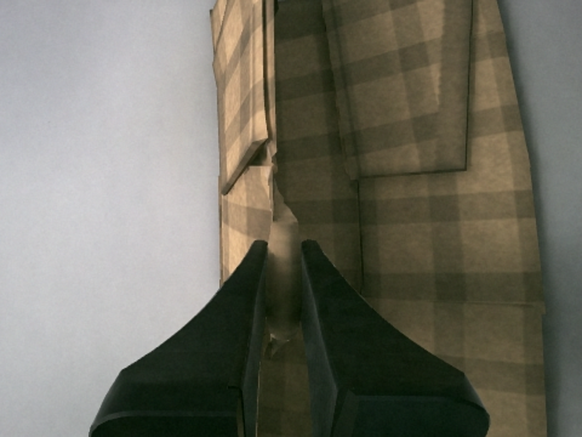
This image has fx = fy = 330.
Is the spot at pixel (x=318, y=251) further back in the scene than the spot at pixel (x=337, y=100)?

No

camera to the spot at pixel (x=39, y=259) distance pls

0.249 m

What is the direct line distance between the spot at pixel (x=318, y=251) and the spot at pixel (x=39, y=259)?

0.253 m

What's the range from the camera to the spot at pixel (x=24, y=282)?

0.251 m

